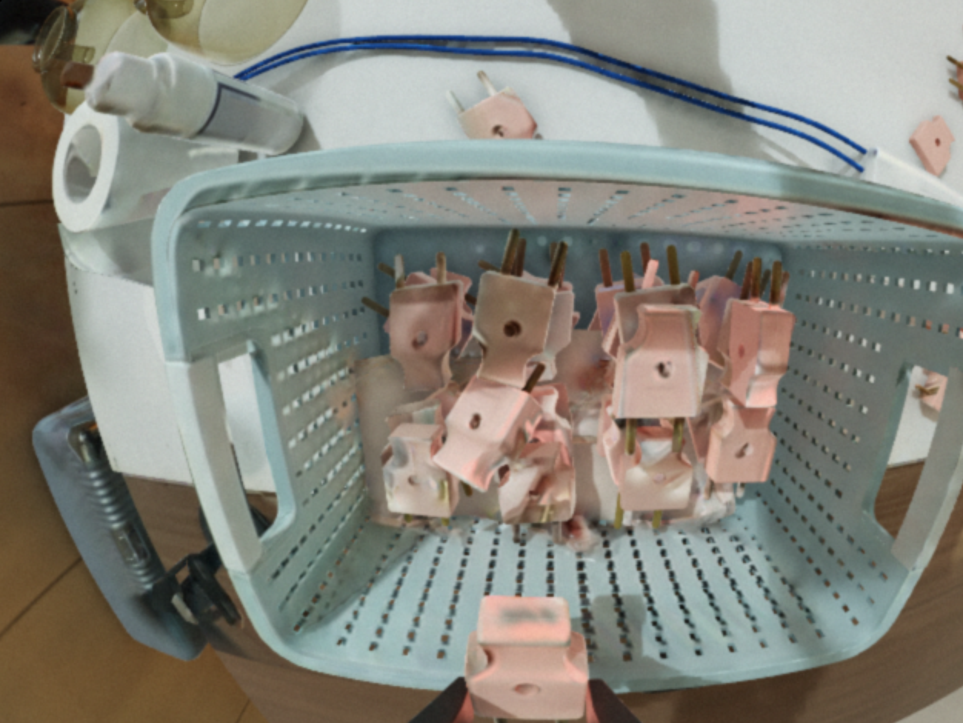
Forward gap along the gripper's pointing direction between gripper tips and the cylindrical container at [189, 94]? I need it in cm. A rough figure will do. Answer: 5 centimetres.
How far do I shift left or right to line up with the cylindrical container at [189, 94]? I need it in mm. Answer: Left: 137 millimetres.
